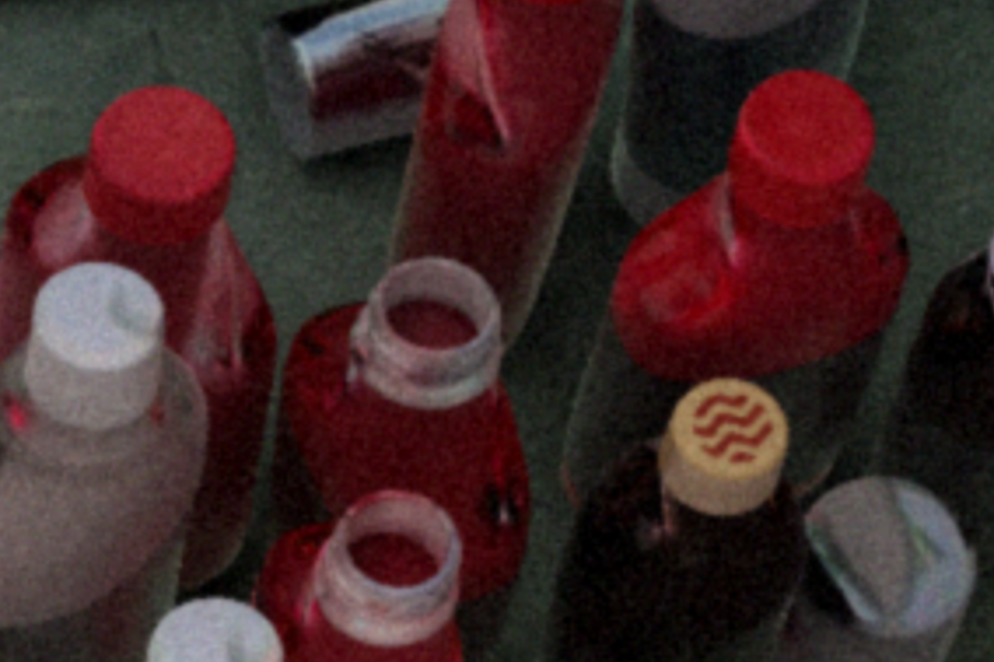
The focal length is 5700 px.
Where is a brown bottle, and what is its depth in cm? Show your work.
Pixel: (715, 607)
Edge pixels: (560, 557), (780, 637)
Size in the image = sqrt((780 - 560)^2 + (637 - 557)^2) = 234 px
Physical size: about 5.2 cm
Distance from the camera = focal length * physical size / size in the image = 5700 * 5.2 / 234 = 126.7 cm
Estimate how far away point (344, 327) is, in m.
1.261
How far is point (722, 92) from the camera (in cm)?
135.0
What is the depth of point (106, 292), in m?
1.171
